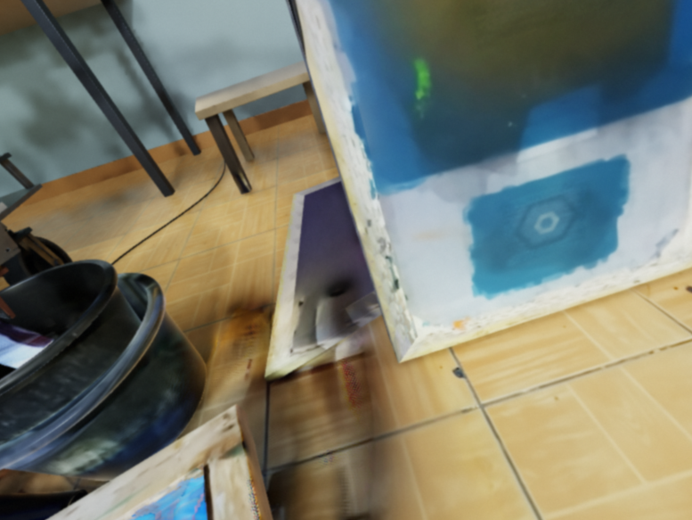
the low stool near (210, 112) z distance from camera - 94.9 centimeters
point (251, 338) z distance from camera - 59.9 centimeters
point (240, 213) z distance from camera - 102.0 centimeters
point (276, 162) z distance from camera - 131.0 centimeters
